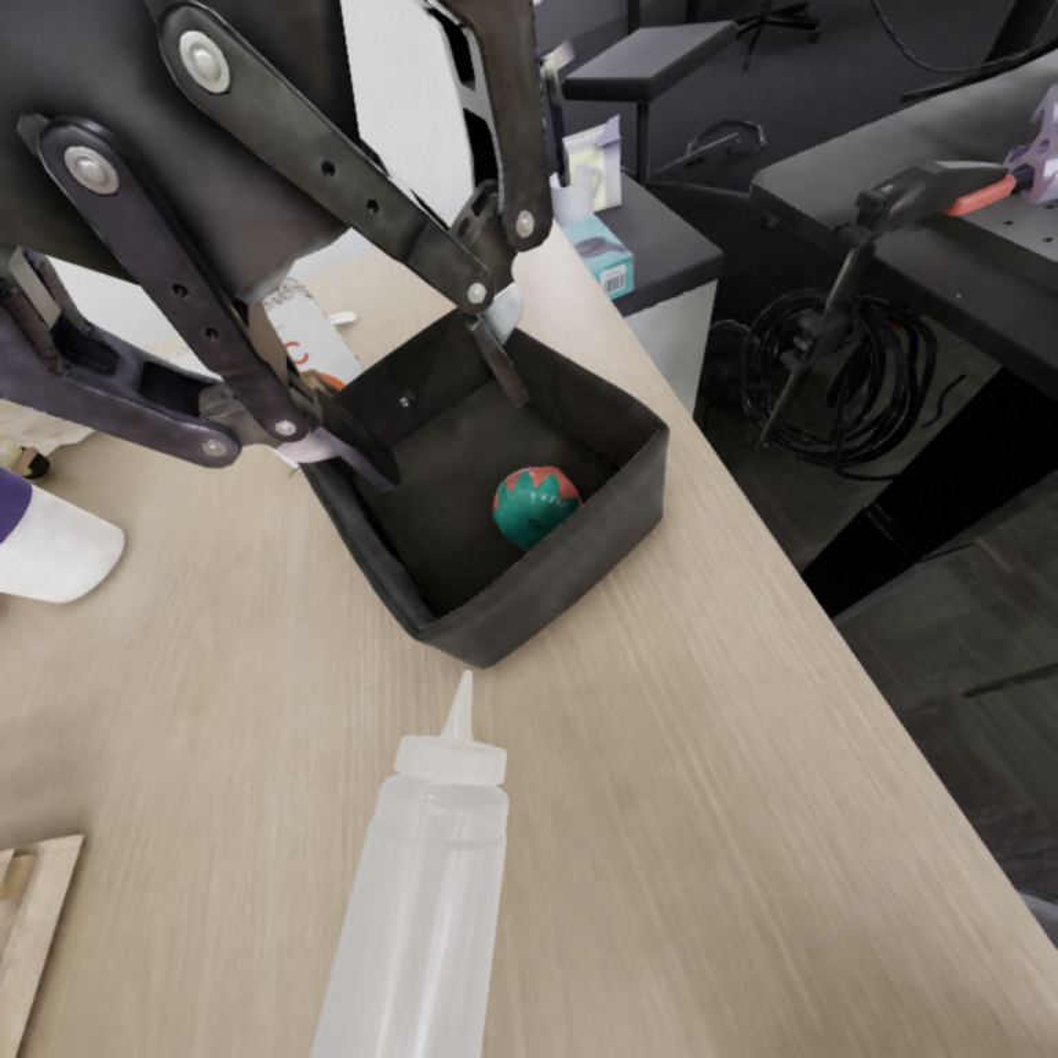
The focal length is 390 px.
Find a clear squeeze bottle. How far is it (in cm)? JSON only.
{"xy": [430, 854], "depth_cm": 12.1}
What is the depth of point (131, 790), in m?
0.211
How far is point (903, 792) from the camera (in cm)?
13.9
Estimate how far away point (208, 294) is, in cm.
8.0
